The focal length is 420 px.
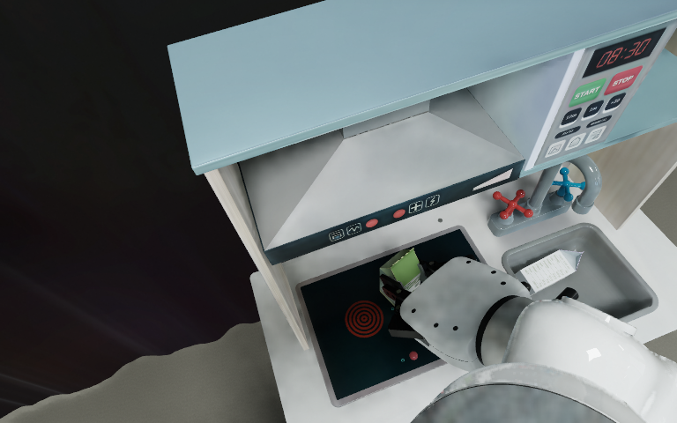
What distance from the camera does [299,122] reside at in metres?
0.26

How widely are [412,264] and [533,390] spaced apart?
38.5cm

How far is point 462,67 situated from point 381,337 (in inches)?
15.56

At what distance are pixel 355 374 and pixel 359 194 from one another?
299 mm

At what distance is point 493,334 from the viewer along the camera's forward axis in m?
0.35

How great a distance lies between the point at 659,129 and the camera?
0.50m

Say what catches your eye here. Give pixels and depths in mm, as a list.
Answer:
- green box [411,273]: 498 mm
- red faucet handle [511,205]: 593 mm
- white milk box [565,264]: 619 mm
- faucet spout [589,196]: 510 mm
- blue faucet handle [563,188]: 608 mm

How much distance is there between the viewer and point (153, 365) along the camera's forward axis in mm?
1384

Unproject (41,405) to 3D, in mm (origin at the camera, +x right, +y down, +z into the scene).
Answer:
(-952, 624, 1344)

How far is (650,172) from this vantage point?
0.53m

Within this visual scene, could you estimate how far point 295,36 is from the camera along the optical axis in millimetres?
303

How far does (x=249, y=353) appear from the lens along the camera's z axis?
1.38 meters

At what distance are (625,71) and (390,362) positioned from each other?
1.333 ft

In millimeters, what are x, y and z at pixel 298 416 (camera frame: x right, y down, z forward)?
(-50, 255, 522)

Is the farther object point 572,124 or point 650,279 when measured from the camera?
point 650,279

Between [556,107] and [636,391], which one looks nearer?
[636,391]

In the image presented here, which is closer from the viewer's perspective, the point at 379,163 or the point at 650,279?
the point at 379,163

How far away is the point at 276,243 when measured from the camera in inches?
13.57
